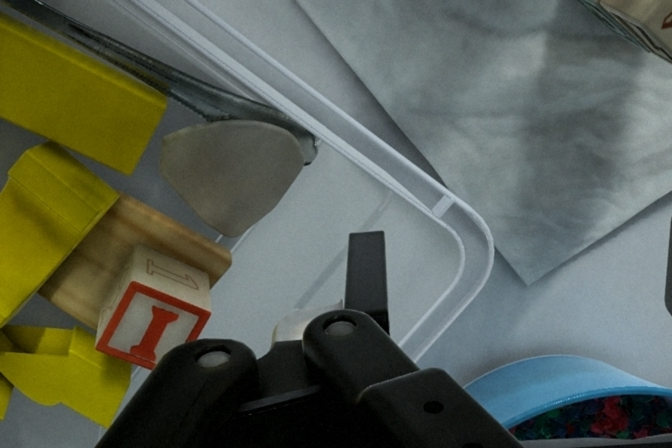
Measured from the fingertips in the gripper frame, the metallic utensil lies 10.2 cm left, 1.5 cm up and 12.0 cm forward.
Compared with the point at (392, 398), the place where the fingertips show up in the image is higher.
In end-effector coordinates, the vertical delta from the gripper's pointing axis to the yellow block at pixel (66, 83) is 1.5 cm up.
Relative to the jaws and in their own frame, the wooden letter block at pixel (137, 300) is 11.2 cm left, 5.6 cm down and 9.4 cm forward.
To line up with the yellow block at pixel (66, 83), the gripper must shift left.
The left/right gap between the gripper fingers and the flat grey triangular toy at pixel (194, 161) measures 9.5 cm left.
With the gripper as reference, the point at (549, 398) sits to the right.
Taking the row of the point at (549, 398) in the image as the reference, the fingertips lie above it.
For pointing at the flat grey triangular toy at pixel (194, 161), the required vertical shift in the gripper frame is down.
